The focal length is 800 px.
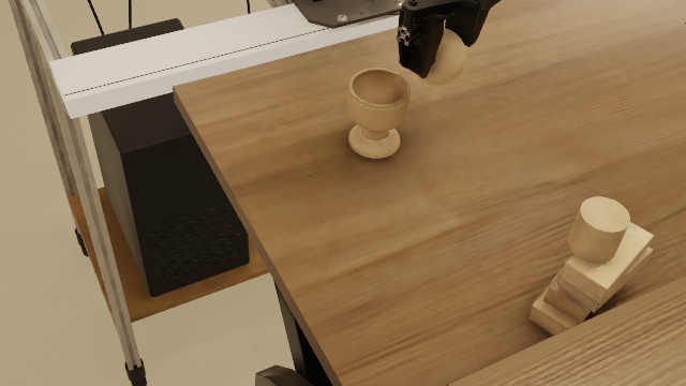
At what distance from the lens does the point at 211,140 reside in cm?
63.4

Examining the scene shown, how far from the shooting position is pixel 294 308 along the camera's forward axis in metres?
0.54

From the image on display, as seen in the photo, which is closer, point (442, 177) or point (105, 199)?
point (442, 177)

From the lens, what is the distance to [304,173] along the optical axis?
0.61 meters

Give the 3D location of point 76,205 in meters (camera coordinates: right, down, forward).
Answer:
(-0.437, 0.020, 1.311)

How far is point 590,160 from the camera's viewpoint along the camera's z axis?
64.0 cm

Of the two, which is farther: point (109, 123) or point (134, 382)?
point (134, 382)

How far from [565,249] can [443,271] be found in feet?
0.31

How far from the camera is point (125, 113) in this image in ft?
3.35

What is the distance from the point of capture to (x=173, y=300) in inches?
46.83

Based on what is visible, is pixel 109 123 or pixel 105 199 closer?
pixel 109 123

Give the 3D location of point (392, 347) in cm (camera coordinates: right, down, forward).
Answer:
(3.2, 9.9, 51.0)

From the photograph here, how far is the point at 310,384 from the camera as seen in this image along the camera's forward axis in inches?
21.71

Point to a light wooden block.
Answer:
(636,243)

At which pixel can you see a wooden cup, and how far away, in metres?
(373,115), 0.592 metres

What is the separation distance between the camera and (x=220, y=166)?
61.5 centimetres

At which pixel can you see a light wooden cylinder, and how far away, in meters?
(606,217), 0.478 meters

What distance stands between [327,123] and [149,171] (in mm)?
426

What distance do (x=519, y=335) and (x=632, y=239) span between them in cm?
9.5

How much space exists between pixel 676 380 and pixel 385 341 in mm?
203
